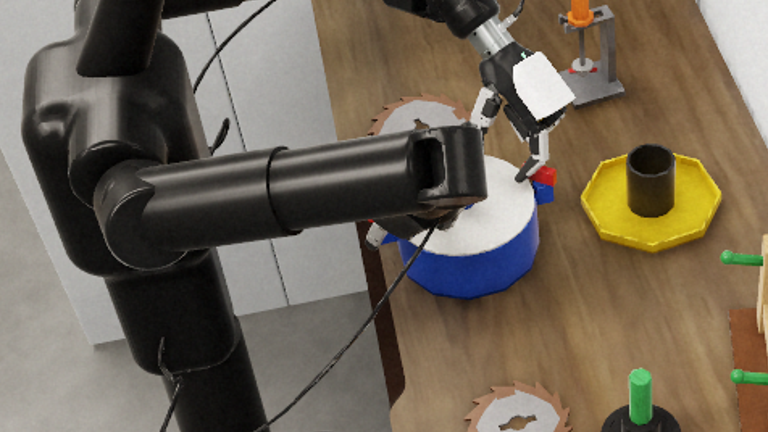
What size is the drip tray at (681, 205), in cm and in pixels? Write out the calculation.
Physical span ≈ 14.0 cm
Edge pixels: (631, 247), (671, 150)
Span in pixels = √((671 − 631)² + (247 − 150)²) = 105 px
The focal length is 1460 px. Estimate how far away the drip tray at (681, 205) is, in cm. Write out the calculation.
Distance = focal length × physical span / span in pixels = 1460 × 14.0 / 105 = 194.7 cm
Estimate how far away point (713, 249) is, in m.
1.923
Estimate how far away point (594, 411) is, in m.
1.757
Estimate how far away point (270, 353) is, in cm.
285.7
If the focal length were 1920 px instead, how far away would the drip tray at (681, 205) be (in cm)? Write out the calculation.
Distance = focal length × physical span / span in pixels = 1920 × 14.0 / 105 = 256.0 cm
